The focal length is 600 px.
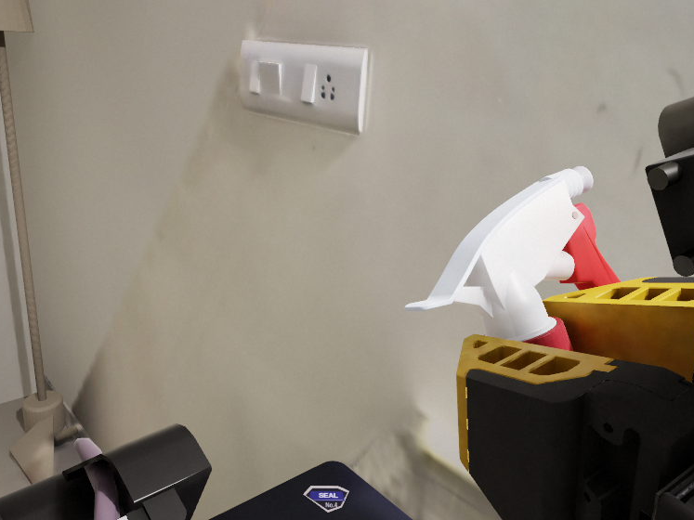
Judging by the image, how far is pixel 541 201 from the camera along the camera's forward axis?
209 millimetres

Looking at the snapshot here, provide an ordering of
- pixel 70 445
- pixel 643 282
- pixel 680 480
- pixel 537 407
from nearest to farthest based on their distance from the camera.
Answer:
pixel 680 480
pixel 537 407
pixel 643 282
pixel 70 445

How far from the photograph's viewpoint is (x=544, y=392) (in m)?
0.14

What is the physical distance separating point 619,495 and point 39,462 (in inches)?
78.10

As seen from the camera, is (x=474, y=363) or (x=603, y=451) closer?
(x=603, y=451)

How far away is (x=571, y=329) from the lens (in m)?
0.21

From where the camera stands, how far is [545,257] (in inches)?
8.16

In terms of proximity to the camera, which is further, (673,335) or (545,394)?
(673,335)

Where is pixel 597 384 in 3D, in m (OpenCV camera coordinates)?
(0.058, 0.029, 0.140)

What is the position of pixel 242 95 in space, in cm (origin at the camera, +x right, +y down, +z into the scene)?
(-14.8, -23.5, 86.0)

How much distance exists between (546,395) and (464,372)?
0.106 ft

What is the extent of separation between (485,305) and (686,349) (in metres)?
0.06

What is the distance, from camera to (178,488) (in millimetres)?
208

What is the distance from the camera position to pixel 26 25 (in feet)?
5.06

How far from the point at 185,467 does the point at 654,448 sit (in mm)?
153

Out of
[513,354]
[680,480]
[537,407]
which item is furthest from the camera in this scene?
[513,354]

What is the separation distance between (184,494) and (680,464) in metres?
0.16

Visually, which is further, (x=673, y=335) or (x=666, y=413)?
(x=673, y=335)

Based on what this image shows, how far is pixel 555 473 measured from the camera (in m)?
0.15

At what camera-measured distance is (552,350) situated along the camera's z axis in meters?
0.17

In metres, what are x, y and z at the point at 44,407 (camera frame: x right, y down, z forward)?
(-0.965, 0.469, 1.921)

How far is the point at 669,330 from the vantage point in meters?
0.18

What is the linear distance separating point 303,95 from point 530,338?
0.61 meters
